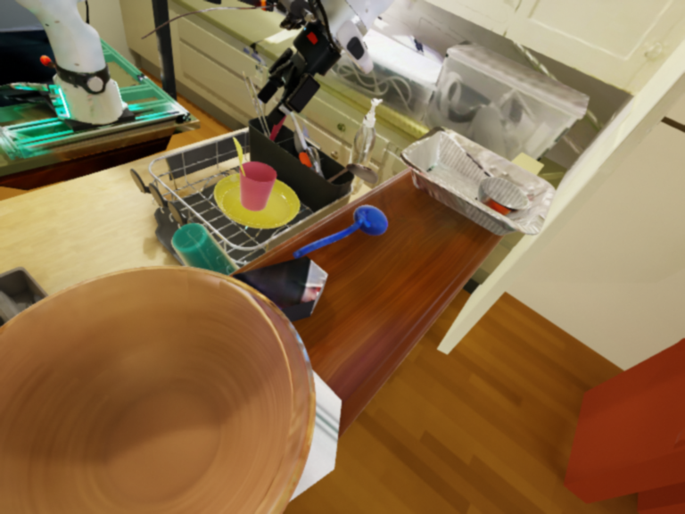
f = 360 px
Tell me how far into the scene the yellow plate at x=284, y=211 sits, measured from the camera. Answer in inches. Tell me briefly.
Answer:
Looks like 32.0in.
Straight-line distance, the spot at pixel x=28, y=293 to the clear pump bottle at x=367, y=134 in inches? Tell me briefly.
Answer:
About 29.9in, straight-line.
Checking: how far is the metal spoon at x=371, y=174 from the yellow plate at x=284, y=211 in inches? Tell me briefly.
Answer:
It comes to 8.4in.
